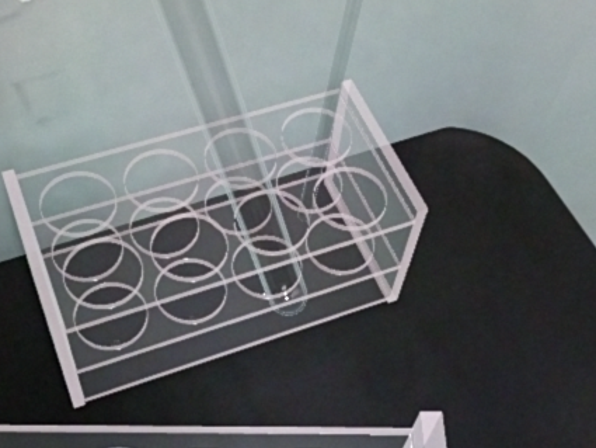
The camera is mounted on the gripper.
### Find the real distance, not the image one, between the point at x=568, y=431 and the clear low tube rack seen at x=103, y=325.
about 21.1 cm

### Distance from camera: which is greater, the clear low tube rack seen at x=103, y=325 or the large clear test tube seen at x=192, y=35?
the clear low tube rack

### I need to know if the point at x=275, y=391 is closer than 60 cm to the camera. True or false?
true

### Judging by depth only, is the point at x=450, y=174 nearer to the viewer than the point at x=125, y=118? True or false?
false

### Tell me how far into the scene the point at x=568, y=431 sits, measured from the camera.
about 41.4 cm

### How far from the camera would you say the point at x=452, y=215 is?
about 47.5 cm

